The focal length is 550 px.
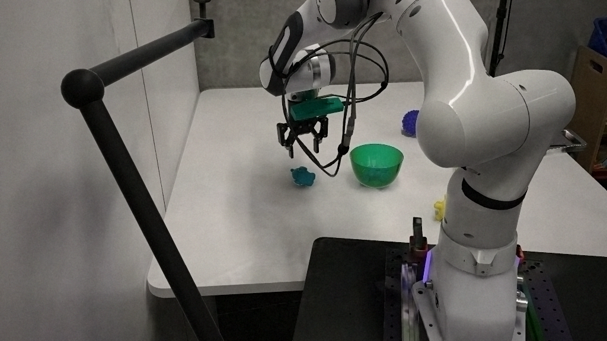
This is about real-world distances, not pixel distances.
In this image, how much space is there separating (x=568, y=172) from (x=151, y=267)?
1.20 metres

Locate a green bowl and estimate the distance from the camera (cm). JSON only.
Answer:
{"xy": [387, 158], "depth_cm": 159.5}

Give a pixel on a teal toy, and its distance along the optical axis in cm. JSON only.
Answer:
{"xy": [307, 177], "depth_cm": 154.0}

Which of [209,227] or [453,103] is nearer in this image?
[453,103]

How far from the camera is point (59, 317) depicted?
746 mm

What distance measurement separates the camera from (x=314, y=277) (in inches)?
41.48

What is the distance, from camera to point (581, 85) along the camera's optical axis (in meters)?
2.21

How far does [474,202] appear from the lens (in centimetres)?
79.2

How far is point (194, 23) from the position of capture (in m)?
0.95

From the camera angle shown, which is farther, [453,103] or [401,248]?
[401,248]

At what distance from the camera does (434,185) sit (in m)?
1.55

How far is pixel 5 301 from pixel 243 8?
66.69 inches

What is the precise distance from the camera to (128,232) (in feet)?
3.60

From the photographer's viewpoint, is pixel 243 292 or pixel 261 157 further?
pixel 261 157

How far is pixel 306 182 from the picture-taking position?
1543mm

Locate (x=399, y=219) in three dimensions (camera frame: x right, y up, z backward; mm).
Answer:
(248, -127, -1401)

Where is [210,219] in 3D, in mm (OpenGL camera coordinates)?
(-242, -127, -1419)

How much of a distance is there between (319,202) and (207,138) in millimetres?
554

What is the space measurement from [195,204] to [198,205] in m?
0.01
